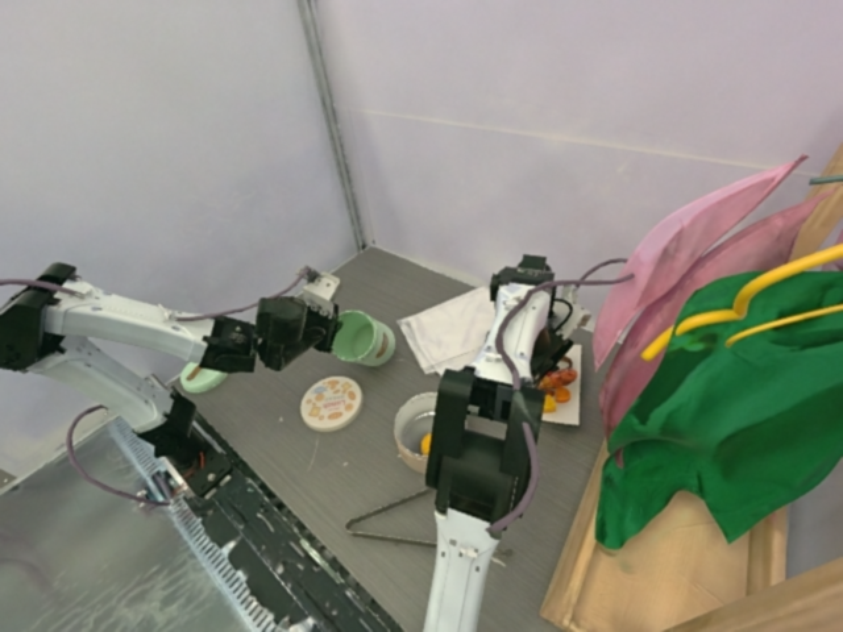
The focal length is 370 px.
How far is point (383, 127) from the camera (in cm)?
99.2
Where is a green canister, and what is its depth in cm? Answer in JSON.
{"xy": [349, 344], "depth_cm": 88.5}
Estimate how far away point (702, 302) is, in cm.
37.2
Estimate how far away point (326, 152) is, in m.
1.100
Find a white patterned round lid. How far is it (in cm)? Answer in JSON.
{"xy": [333, 404], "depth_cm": 80.8}
